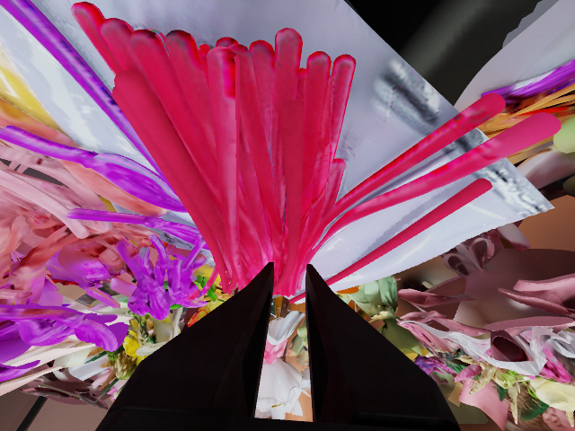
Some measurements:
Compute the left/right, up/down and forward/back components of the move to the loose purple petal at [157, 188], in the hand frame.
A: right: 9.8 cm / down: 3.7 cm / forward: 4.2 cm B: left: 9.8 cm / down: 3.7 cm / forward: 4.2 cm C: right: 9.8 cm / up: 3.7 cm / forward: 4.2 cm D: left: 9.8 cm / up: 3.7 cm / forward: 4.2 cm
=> D: left: 9.8 cm / up: 3.7 cm / forward: 4.2 cm
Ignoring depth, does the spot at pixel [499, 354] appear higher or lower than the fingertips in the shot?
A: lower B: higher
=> A: lower
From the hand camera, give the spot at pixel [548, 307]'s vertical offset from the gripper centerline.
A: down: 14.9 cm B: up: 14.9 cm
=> A: down: 14.9 cm
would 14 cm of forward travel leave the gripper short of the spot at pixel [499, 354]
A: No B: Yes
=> A: No
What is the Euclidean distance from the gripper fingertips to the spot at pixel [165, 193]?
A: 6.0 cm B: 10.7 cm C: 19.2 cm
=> B: 10.7 cm
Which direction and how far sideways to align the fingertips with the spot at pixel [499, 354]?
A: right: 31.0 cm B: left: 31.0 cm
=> A: right: 31.0 cm
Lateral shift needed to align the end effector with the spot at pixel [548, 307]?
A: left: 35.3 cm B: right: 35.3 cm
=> B: right: 35.3 cm
